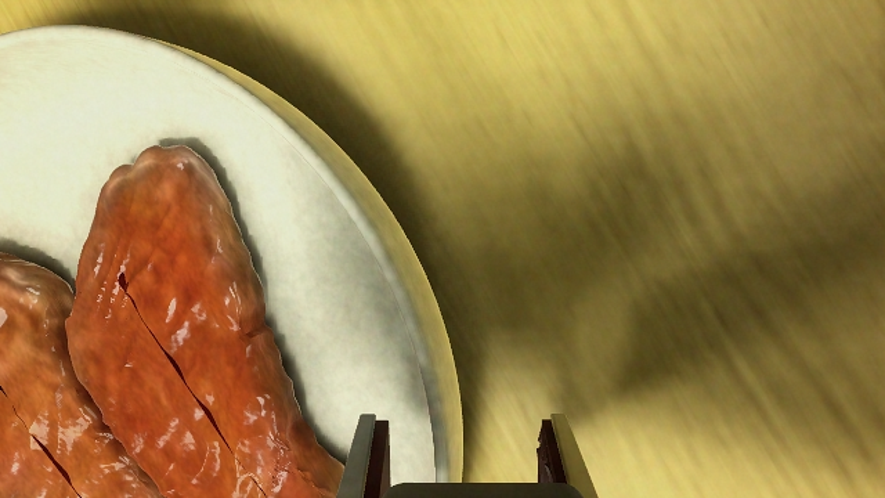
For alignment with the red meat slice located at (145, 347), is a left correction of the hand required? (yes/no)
yes
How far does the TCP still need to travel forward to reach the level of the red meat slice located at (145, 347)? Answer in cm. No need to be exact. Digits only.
4
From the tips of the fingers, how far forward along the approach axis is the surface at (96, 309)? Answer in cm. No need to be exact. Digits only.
5
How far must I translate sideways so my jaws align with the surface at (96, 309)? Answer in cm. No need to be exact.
left: 11
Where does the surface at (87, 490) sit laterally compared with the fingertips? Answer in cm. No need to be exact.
left: 11
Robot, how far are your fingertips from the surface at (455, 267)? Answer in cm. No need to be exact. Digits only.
5
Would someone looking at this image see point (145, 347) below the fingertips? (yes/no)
no
